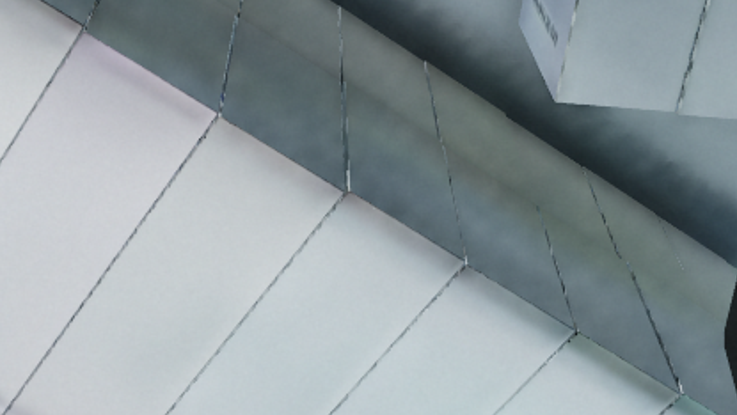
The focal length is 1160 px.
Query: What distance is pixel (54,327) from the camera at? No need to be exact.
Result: 23 centimetres
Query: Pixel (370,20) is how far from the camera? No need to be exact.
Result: 31 centimetres
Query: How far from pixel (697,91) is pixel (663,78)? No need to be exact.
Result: 1 centimetre
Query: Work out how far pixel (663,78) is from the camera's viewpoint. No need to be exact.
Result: 27 centimetres
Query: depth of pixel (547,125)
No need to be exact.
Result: 33 centimetres
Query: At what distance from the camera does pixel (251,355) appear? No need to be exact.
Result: 24 centimetres
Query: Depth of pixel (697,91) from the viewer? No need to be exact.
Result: 27 centimetres
